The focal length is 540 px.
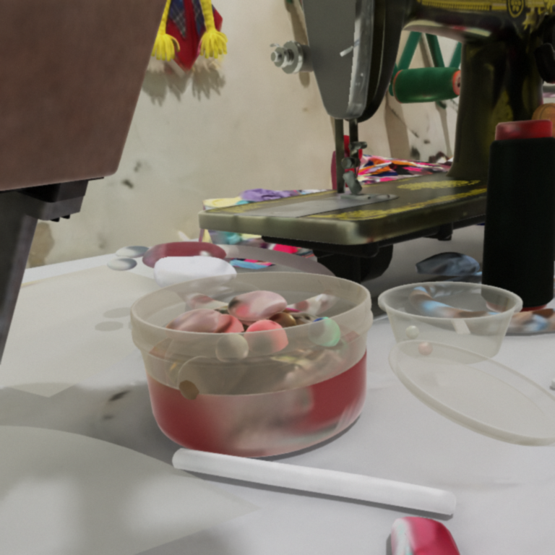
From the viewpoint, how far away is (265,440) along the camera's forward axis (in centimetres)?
19.6

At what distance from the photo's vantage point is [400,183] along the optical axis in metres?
0.528

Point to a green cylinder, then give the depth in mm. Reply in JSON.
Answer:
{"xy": [434, 87], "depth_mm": 885}

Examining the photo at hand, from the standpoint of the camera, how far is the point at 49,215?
0.169 metres

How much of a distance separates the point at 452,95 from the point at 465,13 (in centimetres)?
45.6

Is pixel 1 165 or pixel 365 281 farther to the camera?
pixel 365 281

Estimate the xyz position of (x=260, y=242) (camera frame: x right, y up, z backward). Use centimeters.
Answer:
(-1.8, 3.7, -56.8)

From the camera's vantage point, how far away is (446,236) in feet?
1.361

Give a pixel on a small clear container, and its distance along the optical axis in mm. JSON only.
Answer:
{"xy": [433, 331], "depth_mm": 263}

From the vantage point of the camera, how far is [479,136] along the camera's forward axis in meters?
0.531

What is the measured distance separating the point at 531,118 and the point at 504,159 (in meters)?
0.236

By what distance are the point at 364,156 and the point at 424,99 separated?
0.465ft

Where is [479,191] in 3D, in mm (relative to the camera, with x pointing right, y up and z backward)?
(152, 65, -404)

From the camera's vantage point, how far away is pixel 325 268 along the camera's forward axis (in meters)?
0.369

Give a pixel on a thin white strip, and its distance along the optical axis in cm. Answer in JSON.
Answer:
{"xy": [397, 496], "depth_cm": 16.8}

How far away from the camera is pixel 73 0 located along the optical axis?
12.6cm

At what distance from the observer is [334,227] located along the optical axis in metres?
0.318

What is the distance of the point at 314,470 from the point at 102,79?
0.462 feet

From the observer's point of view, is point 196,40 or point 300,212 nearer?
point 300,212

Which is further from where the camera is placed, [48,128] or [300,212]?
[300,212]
